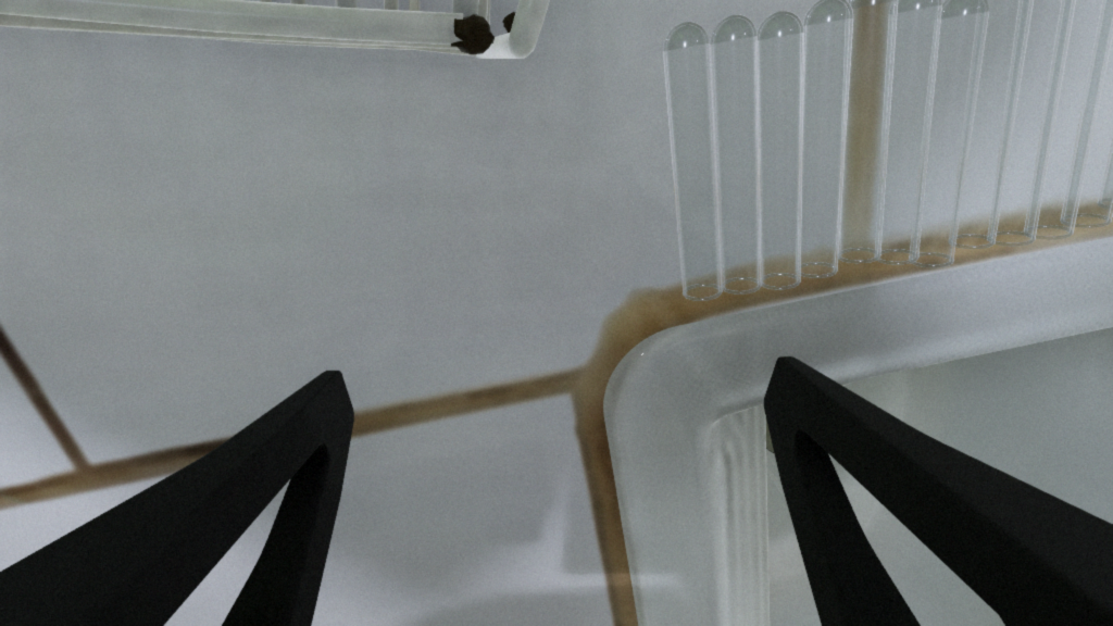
| the clear glass tube at 698,238 real-world length (mm) | 72 |
| the clear glass tube at 698,238 width estimate (mm) | 11 |
| distance from camera to the clear glass tube at 698,238 (mm) | 151 |
